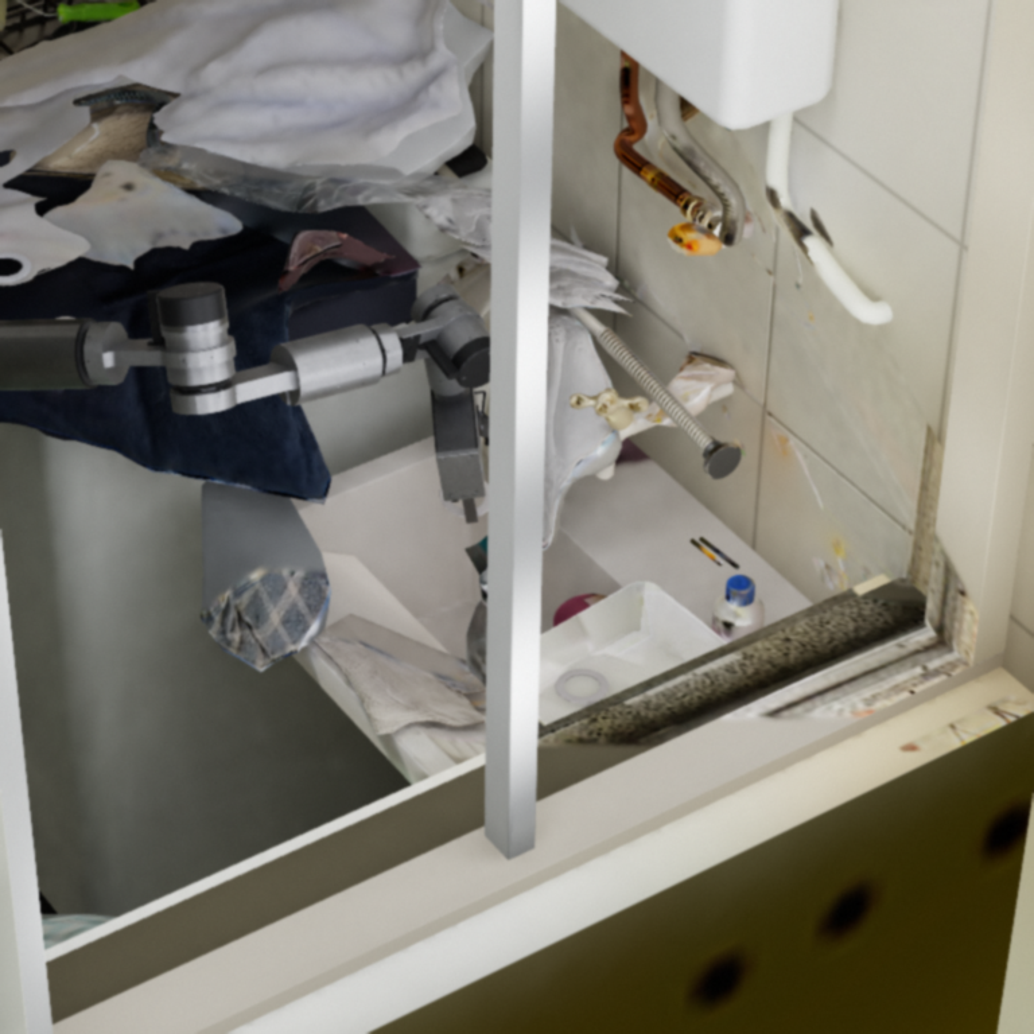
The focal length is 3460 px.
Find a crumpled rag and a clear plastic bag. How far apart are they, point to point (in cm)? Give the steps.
Crumpled rag: pixel (399, 676), depth ≈ 371.9 cm
Clear plastic bag: pixel (338, 183), depth ≈ 387.6 cm
Difference in the image plane ≈ 54.9 cm
Depth difference = 387.6 - 371.9 = 15.7 cm
Distance = √(difference in the image plane² + depth difference²) = √(54.9² + 15.7²) = 57.1 cm
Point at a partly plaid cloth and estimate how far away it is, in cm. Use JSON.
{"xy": [255, 568], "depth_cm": 378.0}
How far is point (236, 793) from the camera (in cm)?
433.3
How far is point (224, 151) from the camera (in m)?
3.95
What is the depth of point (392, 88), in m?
3.97
